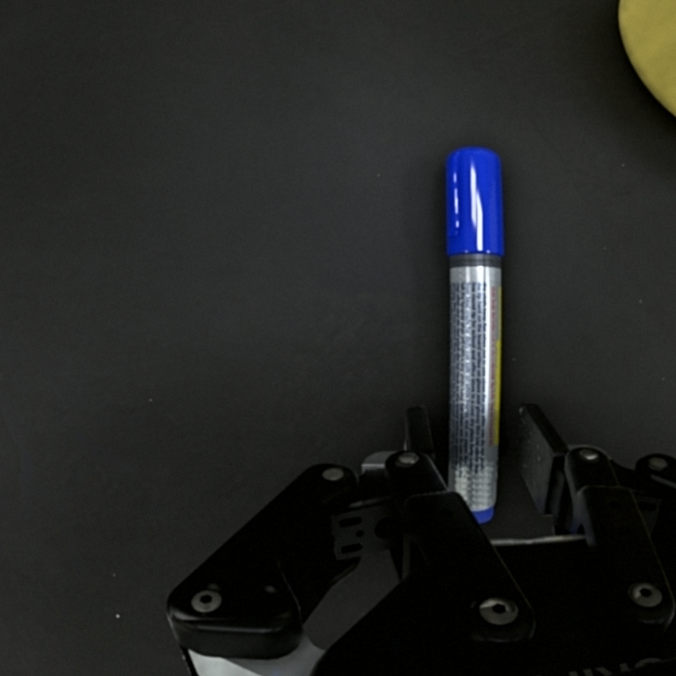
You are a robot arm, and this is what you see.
depth of the spot at (336, 599) - 7 inches.
depth of the marker at (482, 421) - 6 inches.
depth of the spot at (576, 292) - 7 inches.
depth of the spot at (663, 147) - 6 inches.
depth of the spot at (158, 358) - 7 inches.
depth of the spot at (498, 108) - 7 inches.
